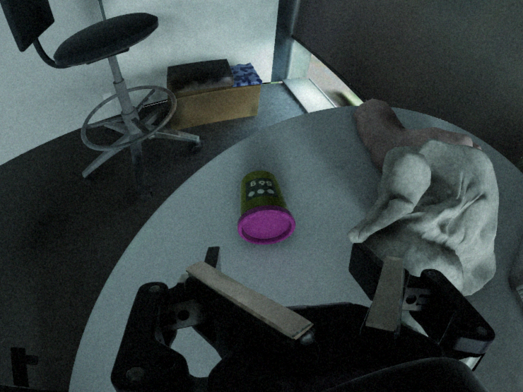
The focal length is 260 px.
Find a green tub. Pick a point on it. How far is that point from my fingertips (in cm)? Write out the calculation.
Where the fingertips would meet: pixel (285, 249), depth ~ 17.3 cm
Green tub: pixel (267, 190), depth ~ 21.8 cm
Forward = object depth - fingertip depth = 21.8 - 17.3 = 4.5 cm
Right of the fingertips ~ -0.9 cm
Down from the fingertips ~ -4.8 cm
Distance = sqrt(forward**2 + right**2 + down**2) = sqrt(4.5**2 + (-0.9)**2 + (-4.8)**2) = 6.6 cm
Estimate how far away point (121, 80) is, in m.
0.87
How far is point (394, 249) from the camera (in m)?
0.16
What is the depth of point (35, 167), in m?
1.24
